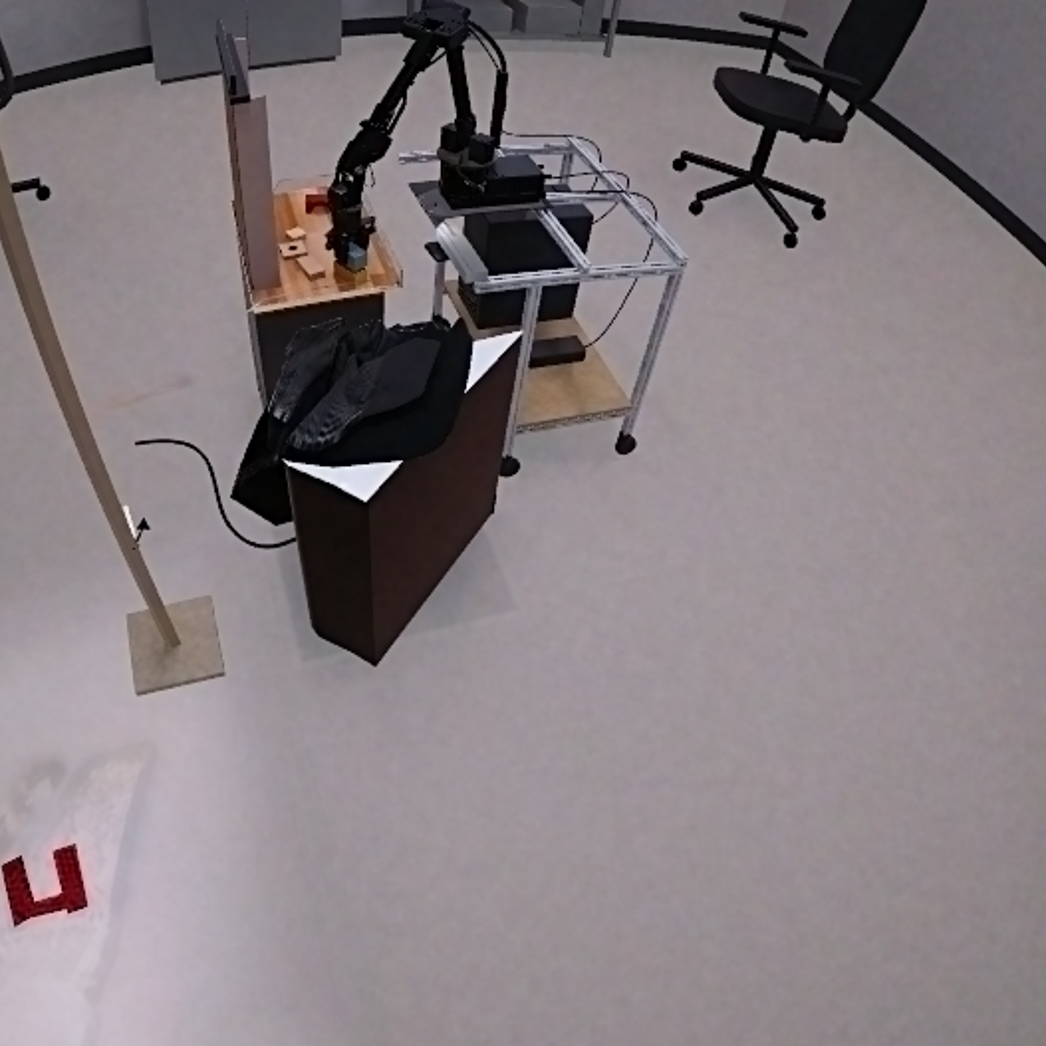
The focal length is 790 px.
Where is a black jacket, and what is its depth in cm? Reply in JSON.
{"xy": [417, 372], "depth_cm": 112.5}
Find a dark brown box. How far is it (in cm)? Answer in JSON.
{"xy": [348, 556], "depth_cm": 121.3}
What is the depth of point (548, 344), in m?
1.734
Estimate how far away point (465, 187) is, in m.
1.330
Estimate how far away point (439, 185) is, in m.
1.367
